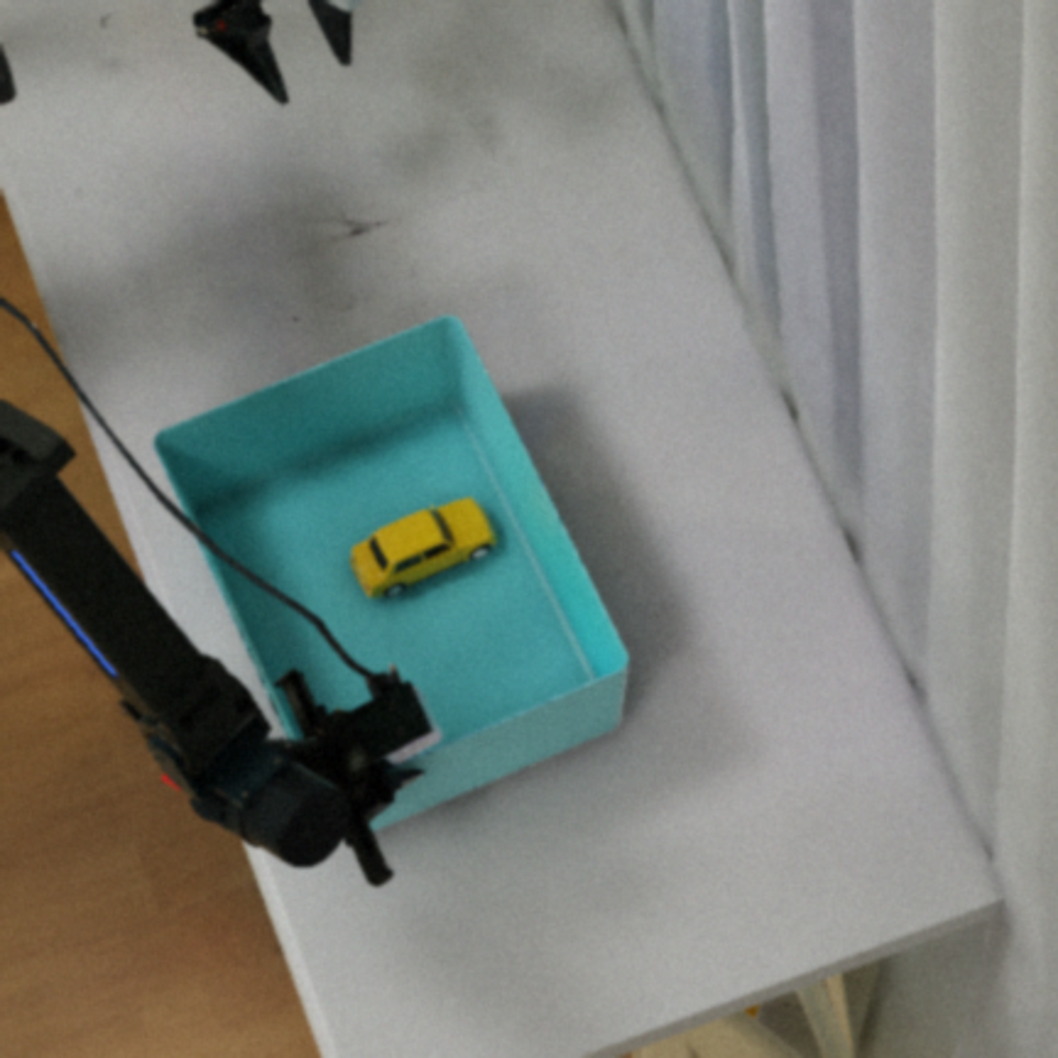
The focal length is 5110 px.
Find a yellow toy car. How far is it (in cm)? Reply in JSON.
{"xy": [417, 552], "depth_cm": 381.8}
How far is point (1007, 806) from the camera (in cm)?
355.7
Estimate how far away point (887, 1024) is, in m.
4.069
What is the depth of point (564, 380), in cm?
393.7
